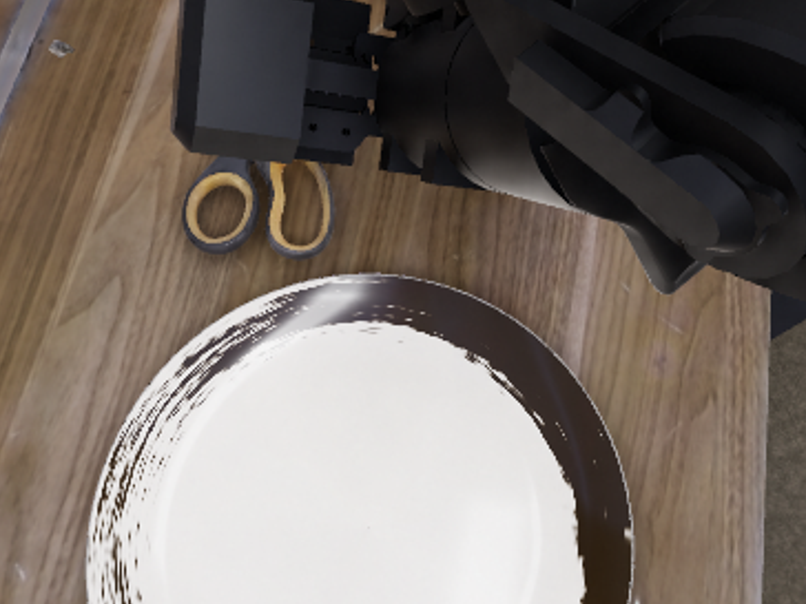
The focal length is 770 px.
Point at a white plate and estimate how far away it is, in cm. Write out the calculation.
Location: (315, 591)
Edges: (86, 560), (633, 560)
Size in the image = 633 - 86 = 547 px
Actual size ≈ 26.1 cm
Distance = focal length · actual size / size in the image = 770 · 26.1 / 547 = 36.7 cm
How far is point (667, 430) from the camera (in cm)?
42.2
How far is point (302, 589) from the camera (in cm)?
37.4
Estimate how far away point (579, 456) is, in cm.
40.2
